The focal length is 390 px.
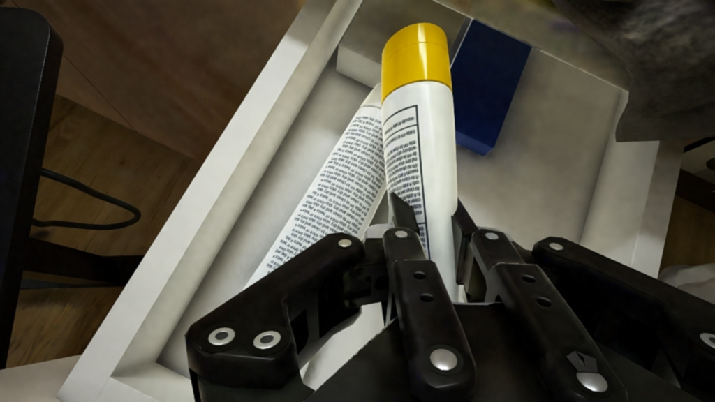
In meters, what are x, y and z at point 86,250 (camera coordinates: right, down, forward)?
(-0.625, 0.115, 0.900)

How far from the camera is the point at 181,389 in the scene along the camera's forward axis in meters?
0.195

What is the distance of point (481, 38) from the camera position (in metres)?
0.282

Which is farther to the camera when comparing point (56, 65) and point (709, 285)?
point (709, 285)

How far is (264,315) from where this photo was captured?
88 mm

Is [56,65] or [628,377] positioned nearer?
[628,377]

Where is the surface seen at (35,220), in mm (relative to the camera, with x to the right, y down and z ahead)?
(-243, 15, 295)

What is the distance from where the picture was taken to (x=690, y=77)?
6.18 inches

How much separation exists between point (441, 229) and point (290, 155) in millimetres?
144

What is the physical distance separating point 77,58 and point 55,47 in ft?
1.419

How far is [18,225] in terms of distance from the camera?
0.742 feet

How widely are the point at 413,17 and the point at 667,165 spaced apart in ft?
0.594

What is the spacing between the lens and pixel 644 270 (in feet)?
0.693

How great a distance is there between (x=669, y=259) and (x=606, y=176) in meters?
1.054

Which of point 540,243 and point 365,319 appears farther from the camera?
point 365,319

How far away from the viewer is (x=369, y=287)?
12.2 centimetres

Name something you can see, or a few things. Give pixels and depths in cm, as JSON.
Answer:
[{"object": "brown panel", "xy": [82, 94], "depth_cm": 79.2}]

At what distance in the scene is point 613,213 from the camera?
0.246 meters
